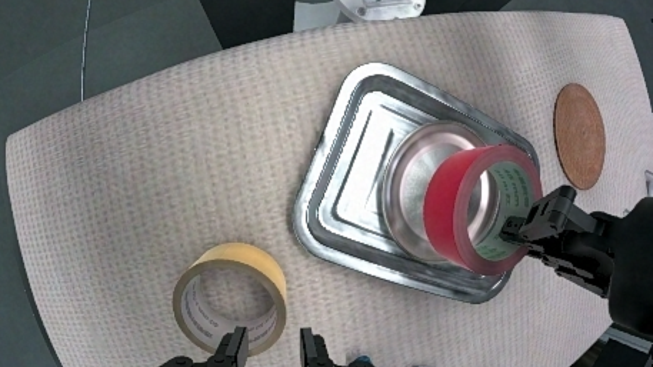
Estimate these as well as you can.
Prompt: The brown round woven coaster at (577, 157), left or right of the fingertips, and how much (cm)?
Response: 40.9 cm to the right.

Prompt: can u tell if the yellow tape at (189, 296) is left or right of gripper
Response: I'd say left.

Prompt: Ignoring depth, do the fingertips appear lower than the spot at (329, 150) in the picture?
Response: Yep.

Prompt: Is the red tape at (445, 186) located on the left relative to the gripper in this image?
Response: Nope

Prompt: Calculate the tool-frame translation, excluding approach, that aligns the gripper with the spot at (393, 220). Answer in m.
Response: The gripper should go 0.107 m to the right and 0.063 m up.

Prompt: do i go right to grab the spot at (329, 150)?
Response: Yep

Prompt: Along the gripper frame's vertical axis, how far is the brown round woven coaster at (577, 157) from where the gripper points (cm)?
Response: It's 11.5 cm up in the gripper's frame.

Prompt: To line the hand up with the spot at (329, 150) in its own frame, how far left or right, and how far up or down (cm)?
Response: Aligning the claw with the spot at (329, 150) in the end effector's frame takes 4.5 cm to the right and 12.8 cm up.

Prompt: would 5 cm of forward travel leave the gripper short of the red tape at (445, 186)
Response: Nope

